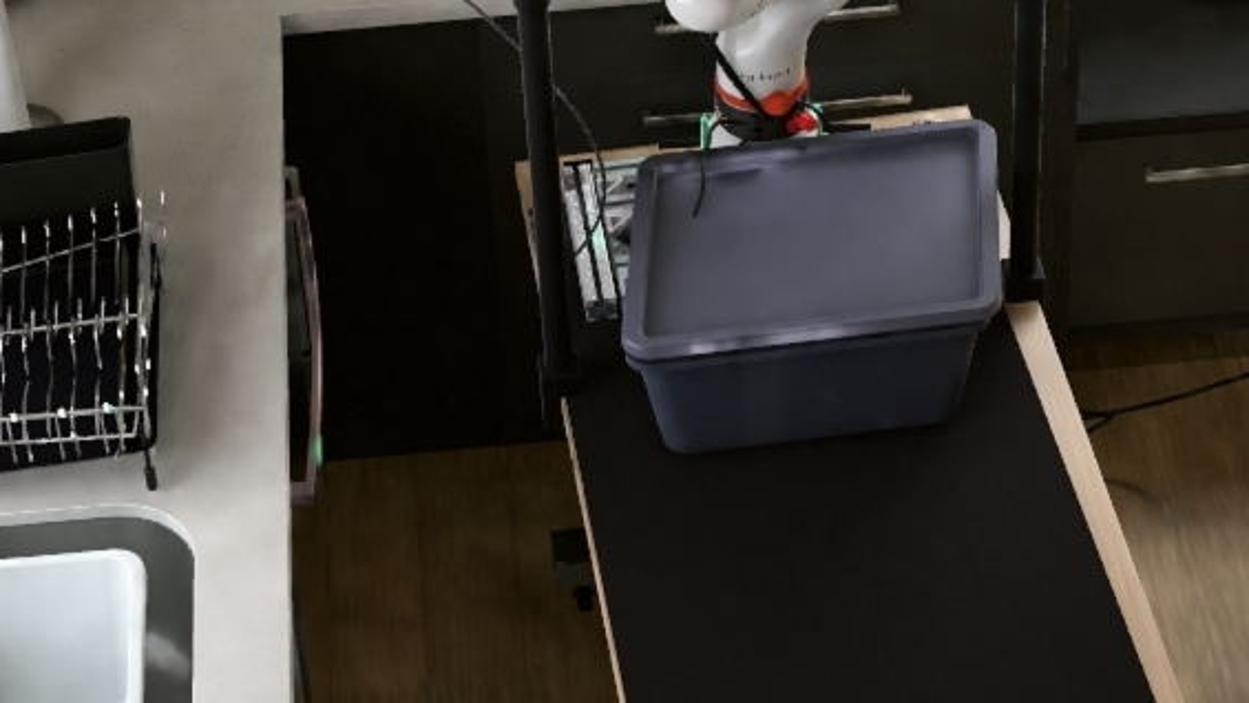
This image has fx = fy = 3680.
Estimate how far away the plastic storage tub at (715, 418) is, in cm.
438.3
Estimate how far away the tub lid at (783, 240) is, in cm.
441.2
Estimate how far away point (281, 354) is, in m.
4.406
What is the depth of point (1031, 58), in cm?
435.0
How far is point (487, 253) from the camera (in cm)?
525.5
